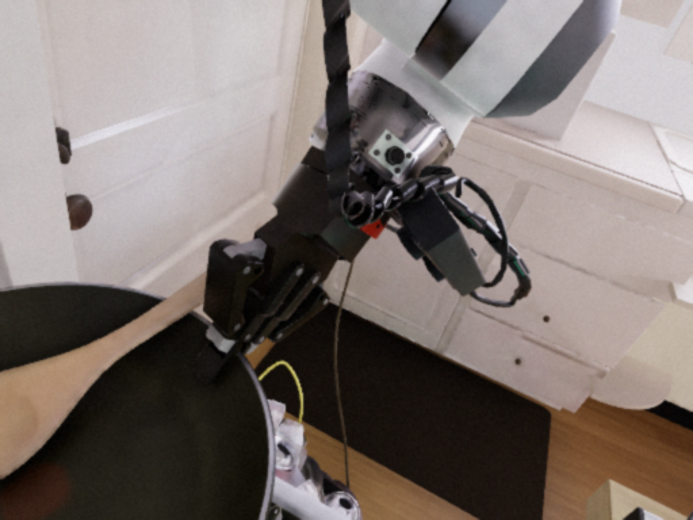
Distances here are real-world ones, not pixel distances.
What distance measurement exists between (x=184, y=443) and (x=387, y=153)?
230 mm

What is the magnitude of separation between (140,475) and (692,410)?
2011 millimetres

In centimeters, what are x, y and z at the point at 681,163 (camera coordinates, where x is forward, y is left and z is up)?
(127.9, -91.8, 26.5)

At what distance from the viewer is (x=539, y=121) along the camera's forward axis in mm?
1207

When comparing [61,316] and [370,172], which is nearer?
[370,172]

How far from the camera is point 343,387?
1.583 meters

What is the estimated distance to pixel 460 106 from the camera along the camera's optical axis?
27.8 cm

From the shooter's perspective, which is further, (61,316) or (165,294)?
(165,294)

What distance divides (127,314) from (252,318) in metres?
0.106

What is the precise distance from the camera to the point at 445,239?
0.231m

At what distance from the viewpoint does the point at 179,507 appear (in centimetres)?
28.1

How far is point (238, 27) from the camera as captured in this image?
3.226 ft

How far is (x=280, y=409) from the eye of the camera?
63.8 cm

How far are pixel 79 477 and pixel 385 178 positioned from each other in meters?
0.261

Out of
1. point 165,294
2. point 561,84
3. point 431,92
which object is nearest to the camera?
point 561,84

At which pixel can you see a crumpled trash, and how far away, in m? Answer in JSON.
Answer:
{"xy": [294, 434], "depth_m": 0.635}

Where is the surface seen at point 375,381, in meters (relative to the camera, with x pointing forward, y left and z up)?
(1.635, -0.102, -0.425)

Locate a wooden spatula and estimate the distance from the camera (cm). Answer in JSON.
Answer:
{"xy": [45, 408], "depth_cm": 28.6}

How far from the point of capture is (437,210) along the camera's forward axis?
23.6 cm
